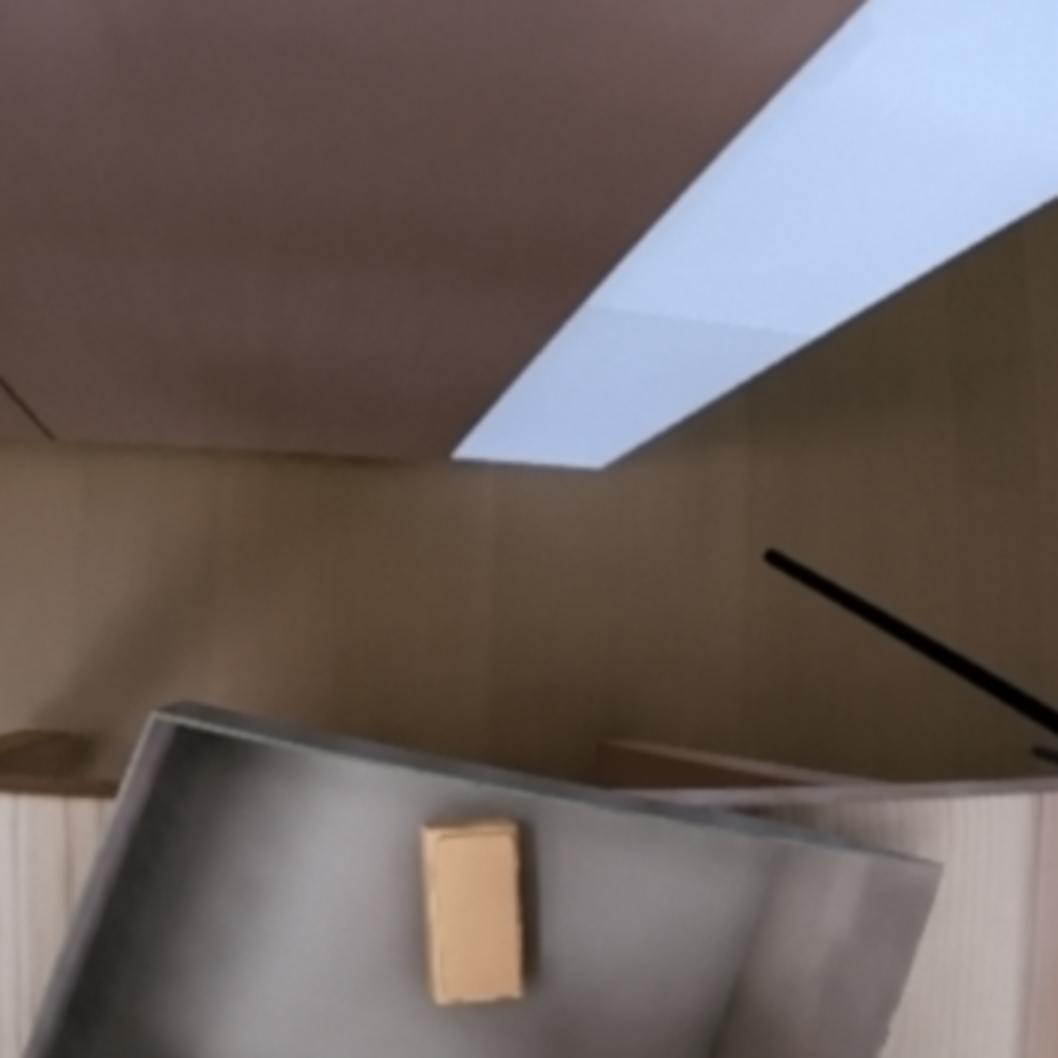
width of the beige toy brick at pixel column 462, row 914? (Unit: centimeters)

I'd say 1.7 cm.

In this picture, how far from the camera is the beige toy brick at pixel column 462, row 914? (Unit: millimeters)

I'd say 186 mm.

